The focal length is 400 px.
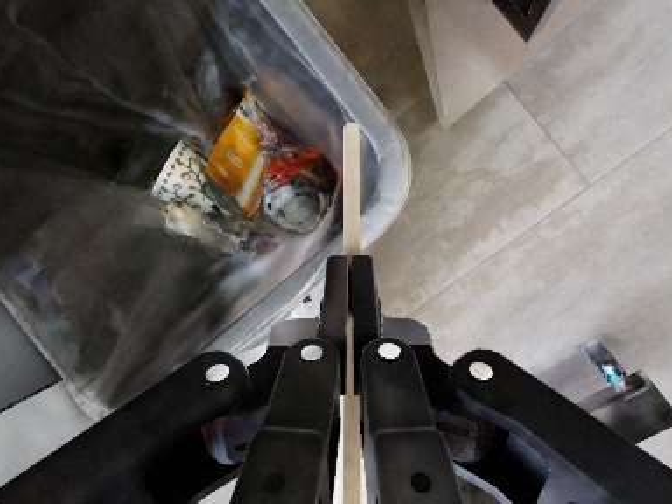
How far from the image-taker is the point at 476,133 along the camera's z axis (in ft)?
2.490

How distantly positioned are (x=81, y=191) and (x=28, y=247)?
106 mm

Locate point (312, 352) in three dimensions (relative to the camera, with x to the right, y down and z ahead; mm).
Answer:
(-5, 21, 85)

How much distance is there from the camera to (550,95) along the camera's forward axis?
713 mm

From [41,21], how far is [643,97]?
85.5cm

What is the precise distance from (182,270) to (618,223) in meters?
0.748

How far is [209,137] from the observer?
50.7 cm

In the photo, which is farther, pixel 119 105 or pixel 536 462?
pixel 119 105

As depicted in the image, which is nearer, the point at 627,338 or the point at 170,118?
the point at 170,118

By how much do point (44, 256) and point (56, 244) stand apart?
0.018 meters

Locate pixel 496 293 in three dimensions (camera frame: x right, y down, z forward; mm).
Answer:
(326, 84, 802)

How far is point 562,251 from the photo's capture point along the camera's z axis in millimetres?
754

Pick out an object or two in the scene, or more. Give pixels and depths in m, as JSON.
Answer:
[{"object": "orange snack bag", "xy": [228, 167], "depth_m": 0.489}]

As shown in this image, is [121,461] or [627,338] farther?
[627,338]

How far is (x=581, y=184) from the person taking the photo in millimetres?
724

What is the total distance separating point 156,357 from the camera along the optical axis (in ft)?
1.417

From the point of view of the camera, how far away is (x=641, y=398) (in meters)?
0.614

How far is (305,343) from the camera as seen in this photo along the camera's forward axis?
0.088m
